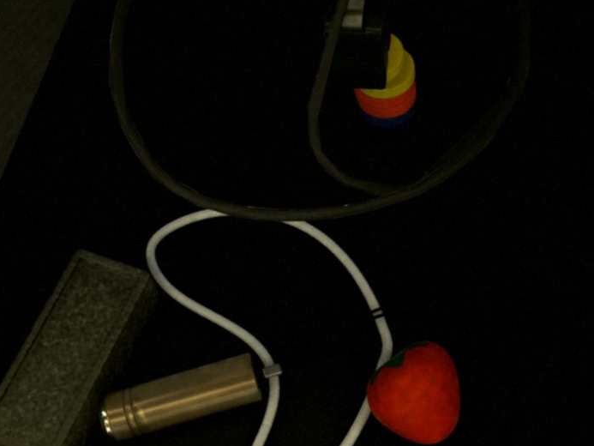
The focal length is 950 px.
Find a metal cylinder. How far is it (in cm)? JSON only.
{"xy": [130, 405], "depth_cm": 49.7}
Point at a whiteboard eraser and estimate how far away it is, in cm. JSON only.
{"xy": [78, 325], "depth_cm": 52.7}
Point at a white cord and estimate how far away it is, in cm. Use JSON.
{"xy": [249, 337], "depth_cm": 52.7}
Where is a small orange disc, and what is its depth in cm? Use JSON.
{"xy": [382, 112], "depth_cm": 57.9}
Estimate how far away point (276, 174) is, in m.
0.589
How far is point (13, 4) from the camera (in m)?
1.786
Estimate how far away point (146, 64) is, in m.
0.658
